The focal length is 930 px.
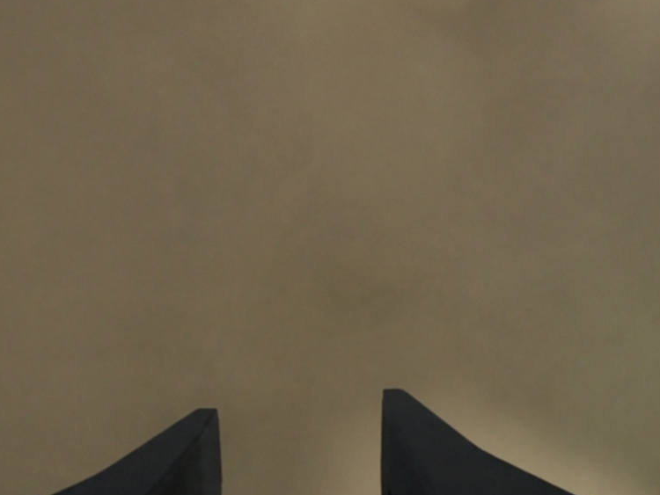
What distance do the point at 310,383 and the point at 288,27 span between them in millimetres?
67

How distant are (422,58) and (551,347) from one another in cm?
5.9

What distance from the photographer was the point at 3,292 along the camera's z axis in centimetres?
17.0

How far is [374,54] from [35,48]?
0.182 feet

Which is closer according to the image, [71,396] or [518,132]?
[518,132]

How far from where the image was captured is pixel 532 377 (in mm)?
174

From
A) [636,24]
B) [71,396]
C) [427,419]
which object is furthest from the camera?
[71,396]

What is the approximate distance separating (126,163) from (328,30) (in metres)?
0.041

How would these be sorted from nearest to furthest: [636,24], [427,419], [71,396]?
[427,419], [636,24], [71,396]

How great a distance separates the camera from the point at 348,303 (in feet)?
0.555

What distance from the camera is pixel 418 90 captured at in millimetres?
153

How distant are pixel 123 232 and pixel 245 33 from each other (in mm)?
42

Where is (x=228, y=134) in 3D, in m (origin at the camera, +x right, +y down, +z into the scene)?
(-0.017, -0.019, 0.157)

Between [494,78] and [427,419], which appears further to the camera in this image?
[494,78]

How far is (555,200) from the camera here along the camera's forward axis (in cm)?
16.0

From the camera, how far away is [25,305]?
171mm

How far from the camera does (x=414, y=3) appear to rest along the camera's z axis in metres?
0.148

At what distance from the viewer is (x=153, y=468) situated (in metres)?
0.094

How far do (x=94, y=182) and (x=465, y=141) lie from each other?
0.210 ft

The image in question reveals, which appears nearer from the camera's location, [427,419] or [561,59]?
[427,419]

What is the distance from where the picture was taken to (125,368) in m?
0.175

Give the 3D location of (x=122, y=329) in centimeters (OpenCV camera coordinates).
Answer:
(-3.8, 1.5, 17.2)

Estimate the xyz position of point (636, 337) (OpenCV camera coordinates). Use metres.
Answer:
(0.056, 0.016, 0.170)
